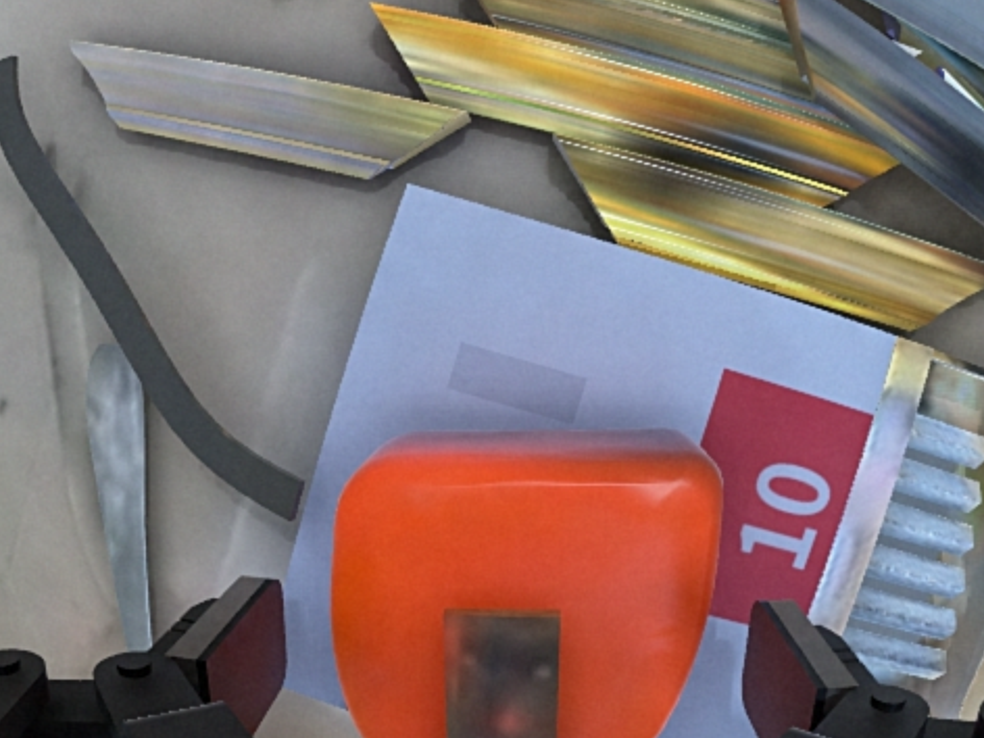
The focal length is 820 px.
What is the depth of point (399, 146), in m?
0.186
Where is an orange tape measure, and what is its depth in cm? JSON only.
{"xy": [474, 659], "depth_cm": 13.3}
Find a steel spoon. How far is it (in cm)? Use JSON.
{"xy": [126, 501], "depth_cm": 19.8}
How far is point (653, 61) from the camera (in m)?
0.185
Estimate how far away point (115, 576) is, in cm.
19.9
